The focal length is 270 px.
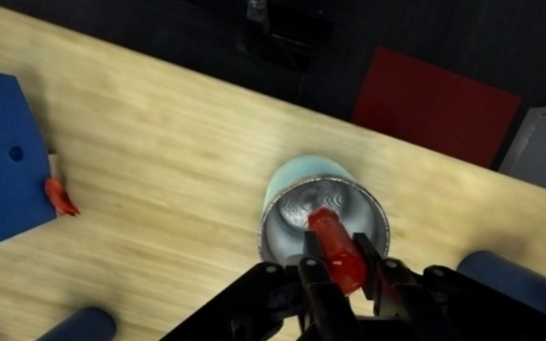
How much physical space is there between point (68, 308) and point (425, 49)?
47.71 inches

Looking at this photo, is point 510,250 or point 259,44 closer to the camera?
point 510,250

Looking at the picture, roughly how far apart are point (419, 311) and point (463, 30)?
1.24m

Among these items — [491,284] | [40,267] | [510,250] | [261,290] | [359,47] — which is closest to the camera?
[261,290]

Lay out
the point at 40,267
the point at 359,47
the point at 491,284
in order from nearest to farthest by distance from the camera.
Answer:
the point at 491,284 → the point at 40,267 → the point at 359,47

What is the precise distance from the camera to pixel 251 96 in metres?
0.27

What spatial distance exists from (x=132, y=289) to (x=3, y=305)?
0.497 ft

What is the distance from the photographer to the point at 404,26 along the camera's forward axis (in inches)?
38.39

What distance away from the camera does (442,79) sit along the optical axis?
3.275 ft

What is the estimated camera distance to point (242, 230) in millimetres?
294

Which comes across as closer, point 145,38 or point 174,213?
point 174,213

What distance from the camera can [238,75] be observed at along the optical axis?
103.8 cm

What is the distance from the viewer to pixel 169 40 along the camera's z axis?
3.376 feet

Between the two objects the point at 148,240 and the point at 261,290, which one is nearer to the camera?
the point at 261,290

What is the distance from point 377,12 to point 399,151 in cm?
93.3

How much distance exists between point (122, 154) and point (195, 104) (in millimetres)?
93

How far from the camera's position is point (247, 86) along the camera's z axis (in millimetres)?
1043

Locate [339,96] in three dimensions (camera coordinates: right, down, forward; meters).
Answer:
(0.257, -0.288, 1.030)

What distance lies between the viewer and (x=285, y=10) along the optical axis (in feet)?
2.94

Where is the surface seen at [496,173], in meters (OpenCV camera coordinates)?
(0.235, 0.003, 0.269)

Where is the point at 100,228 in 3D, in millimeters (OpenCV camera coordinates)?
(-187, 63, 302)

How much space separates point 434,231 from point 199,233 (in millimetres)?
258

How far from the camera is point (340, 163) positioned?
0.28m
